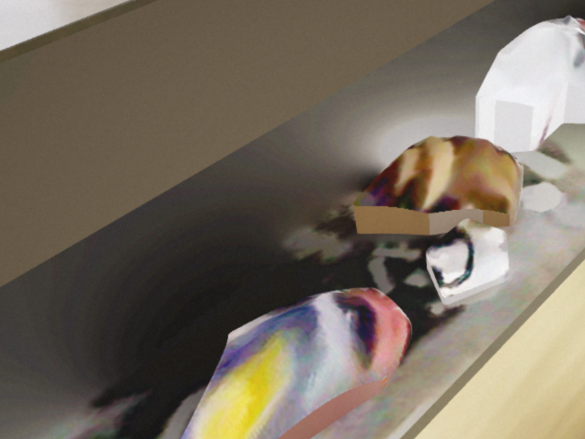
Q1. Depth to the point at column 195, row 416, please.
1) 21.5 cm 2) 43.8 cm 3) 89.0 cm
A1. 2)

Q2. Between the point at column 345, row 373 and the white block at column 480, row 266, how far is it?
1) 18.7 cm 2) 13.0 cm
A2. 1)

Q3. Which has the lower depth value, the point at column 302, row 365 or the white block at column 480, row 266?
1) the white block at column 480, row 266 2) the point at column 302, row 365
A3. 2)

Q4. At what distance from the camera does the point at column 544, row 48 appear?
1) 70.0 cm 2) 132.0 cm
A4. 1)

Q5. Is the point at column 490, row 259 in front of the point at column 320, row 379, as seen from the camera?
1) No 2) Yes
A5. 1)

